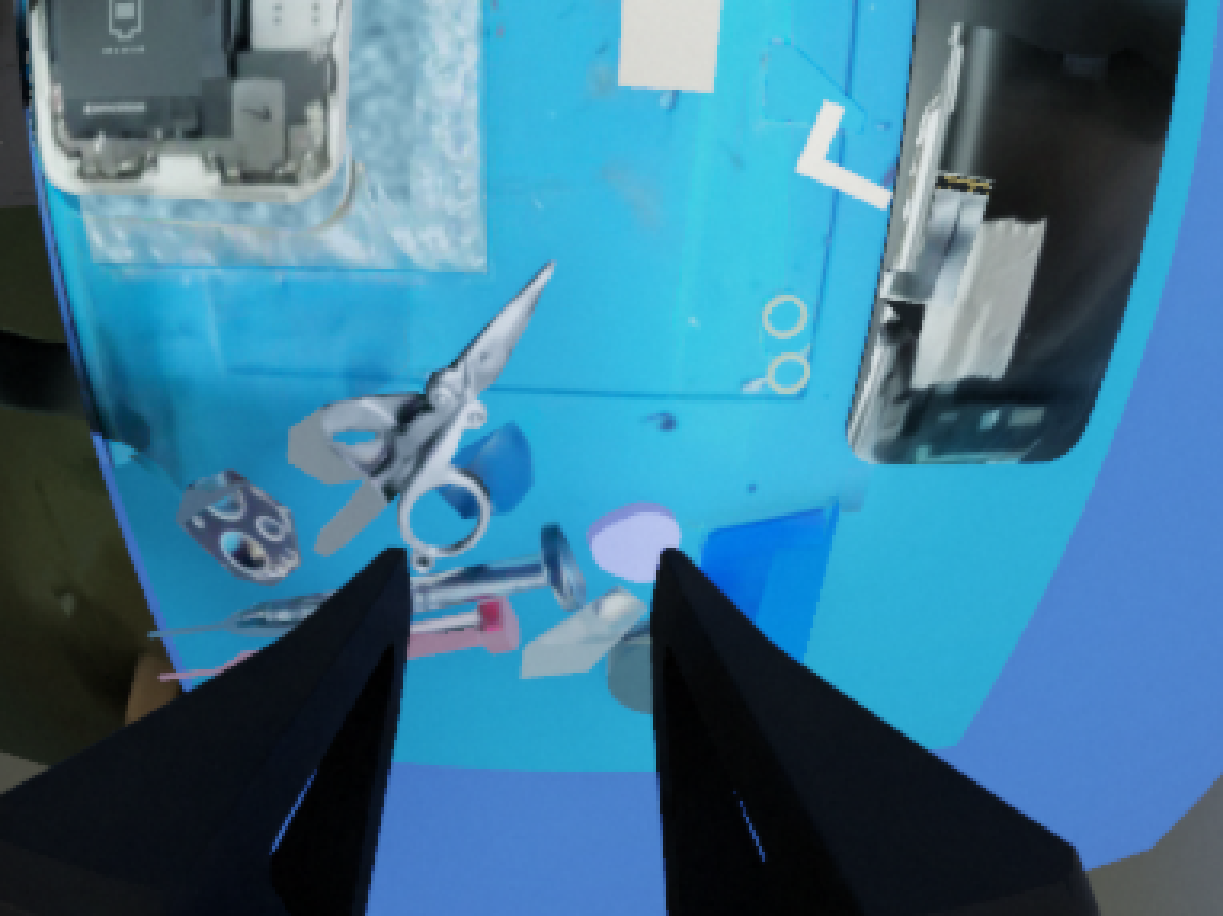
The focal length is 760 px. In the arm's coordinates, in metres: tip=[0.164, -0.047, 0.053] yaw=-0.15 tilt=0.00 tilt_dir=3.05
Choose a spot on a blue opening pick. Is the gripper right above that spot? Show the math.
Blue opening pick: at (504, 478)
Where the gripper would land: (541, 381)
Error right in the picture ≈ -0.007 m
Error up in the picture ≈ -0.024 m
Picture right, in the arm's axes = (cos(yaw), sin(yaw)) = (cos(-0.15), sin(-0.15)) = (0.989, -0.149)
Picture up, in the arm's axes = (-sin(yaw), cos(yaw)) = (0.149, 0.989)
Move = error right × picture right + error up × picture up = -0.007 × (0.989, -0.149) + (-0.024) × (0.149, 0.989) = (-0.010, -0.023) m
Target = tip + move = (0.164, -0.047) + (-0.010, -0.023) = (0.154, -0.070) m
Distance to move = √((-0.010)² + (-0.023)²) = 0.025 m
Lined up (within 0.02 m)? 0.025 ≥ 0.02, so no
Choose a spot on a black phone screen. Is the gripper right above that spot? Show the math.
Black phone screen: at (1042, 257)
Where the gripper would land: (541, 381)
Error right in the picture ≈ 0.115 m
Error up in the picture ≈ 0.039 m
Picture right, in the arm's axes = (cos(yaw), sin(yaw)) = (cos(-0.15), sin(-0.15)) = (0.989, -0.149)
Picture up, in the arm's axes = (-sin(yaw), cos(yaw)) = (0.149, 0.989)
Move = error right × picture right + error up × picture up = 0.115 × (0.989, -0.149) + 0.039 × (0.149, 0.989) = (0.120, 0.021) m
Target = tip + move = (0.164, -0.047) + (0.120, 0.021) = (0.284, -0.026) m
Distance to move = √(0.120² + 0.021²) = 0.122 m
Lined up (within 0.02 m)? 0.122 ≥ 0.02, so no
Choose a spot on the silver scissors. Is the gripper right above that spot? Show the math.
Silver scissors: at (417, 472)
Where the gripper would land: (541, 381)
Error right in the picture ≈ -0.028 m
Error up in the picture ≈ -0.022 m
Picture right, in the arm's axes = (cos(yaw), sin(yaw)) = (cos(-0.15), sin(-0.15)) = (0.989, -0.149)
Picture up, in the arm's axes = (-sin(yaw), cos(yaw)) = (0.149, 0.989)
Move = error right × picture right + error up × picture up = -0.028 × (0.989, -0.149) + (-0.022) × (0.149, 0.989) = (-0.031, -0.018) m
Target = tip + move = (0.164, -0.047) + (-0.031, -0.018) = (0.133, -0.065) m
Distance to move = √((-0.031)² + (-0.018)²) = 0.036 m
Lined up (within 0.02 m)? 0.036 ≥ 0.02, so no
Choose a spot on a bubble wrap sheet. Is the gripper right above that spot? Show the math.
Bubble wrap sheet: at (430, 139)
Where the gripper would land: (541, 381)
Error right in the picture ≈ -0.023 m
Error up in the picture ≈ 0.054 m
Picture right, in the arm's axes = (cos(yaw), sin(yaw)) = (cos(-0.15), sin(-0.15)) = (0.989, -0.149)
Picture up, in the arm's axes = (-sin(yaw), cos(yaw)) = (0.149, 0.989)
Move = error right × picture right + error up × picture up = -0.023 × (0.989, -0.149) + 0.054 × (0.149, 0.989) = (-0.015, 0.057) m
Target = tip + move = (0.164, -0.047) + (-0.015, 0.057) = (0.149, 0.010) m
Distance to move = √((-0.015)² + 0.057²) = 0.059 m
Lined up (within 0.02 m)? 0.059 ≥ 0.02, so no
